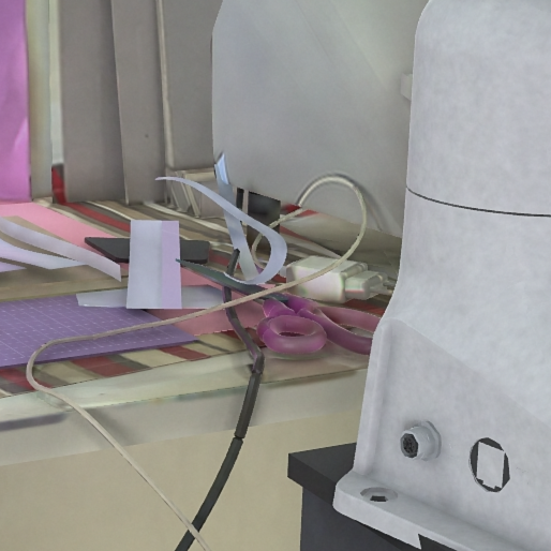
[request] How far does point x=491, y=426 lie from the point of view of this shot? Answer in a sentence.
[reply] The camera is 687 mm from point x=491, y=426.
[request] How far is the dark grey cable at x=257, y=365 from me, looking through this camera? Tell me briefly.
[reply] 932 mm or so.
[request] In the actual world, the wide paper strip at x=153, y=286 is how far from the dark grey cable at x=257, y=365? Tell me briefly.
[reply] About 187 mm.
[request] Give me the direct distance from point x=135, y=140 to the purple scissors at x=310, y=317. Tell me briefly.
[reply] Somewhere around 436 mm.
[request] What's the distance from my viewpoint to the wide paper strip at x=153, y=286? Tell me briefly.
[reply] Approximately 1099 mm.
